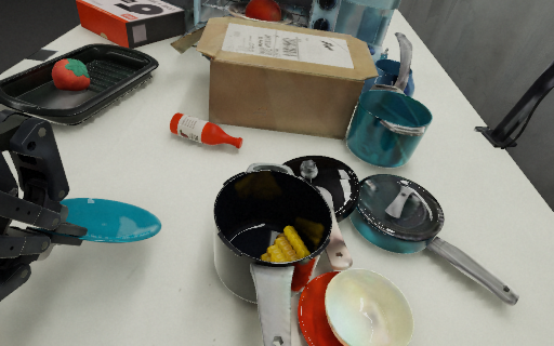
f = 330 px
<question>The spot at [435, 177] vs the cream bowl at [367, 310], which is nearer the lens?</question>
<answer>The cream bowl at [367, 310].</answer>
<question>The spot at [202, 208] vs the brown cardboard box at [248, 63], which is nearer the lens?</question>
<answer>The spot at [202, 208].</answer>
<question>The black saucepan at [249, 214] vs the teal pot at [388, 140], which is nearer the lens?</question>
<answer>The black saucepan.</answer>
